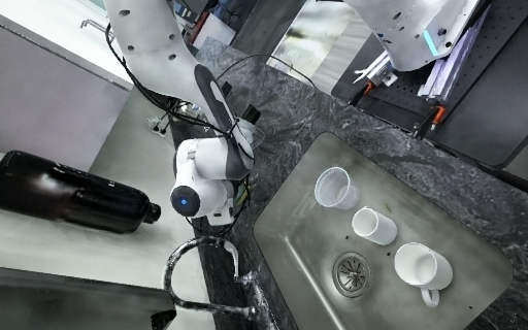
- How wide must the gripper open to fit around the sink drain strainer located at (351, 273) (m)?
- 0.075 m wide.
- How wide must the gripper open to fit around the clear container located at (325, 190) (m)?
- 0.127 m wide.
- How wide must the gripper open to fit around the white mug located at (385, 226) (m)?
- 0.066 m wide.
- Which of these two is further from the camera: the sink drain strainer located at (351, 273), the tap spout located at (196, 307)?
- The sink drain strainer is further.
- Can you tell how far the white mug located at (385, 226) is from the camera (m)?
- About 0.637 m.
